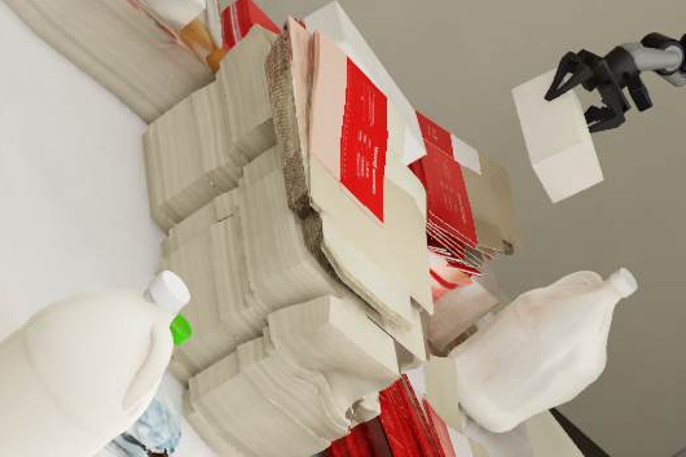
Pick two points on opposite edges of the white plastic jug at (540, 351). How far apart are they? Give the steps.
Physical size ≈ 28.5 cm
Edge pixels: (466, 411), (615, 291)
Apparent size = √((615 − 466)² + (411 − 291)²) = 191 px
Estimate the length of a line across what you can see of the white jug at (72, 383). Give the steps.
Physical size ≈ 15.2 cm
Edge pixels: (24, 322), (114, 437)
Apparent size = √((114 − 24)² + (437 − 322)²) = 146 px
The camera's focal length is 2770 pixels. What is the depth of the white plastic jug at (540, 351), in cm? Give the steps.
Distance = focal length × physical size ÷ apparent size = 2770 × 28.5 ÷ 191 = 413.3 cm
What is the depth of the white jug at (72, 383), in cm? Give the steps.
Distance = focal length × physical size ÷ apparent size = 2770 × 15.2 ÷ 146 = 288.4 cm
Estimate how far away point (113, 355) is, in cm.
282.2
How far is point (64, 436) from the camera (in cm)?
284.8
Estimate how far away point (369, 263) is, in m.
3.393
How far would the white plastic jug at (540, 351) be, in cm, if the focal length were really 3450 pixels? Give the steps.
Distance = focal length × physical size ÷ apparent size = 3450 × 28.5 ÷ 191 = 514.8 cm
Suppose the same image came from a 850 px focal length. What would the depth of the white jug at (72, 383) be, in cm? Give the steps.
Distance = focal length × physical size ÷ apparent size = 850 × 15.2 ÷ 146 = 88.5 cm
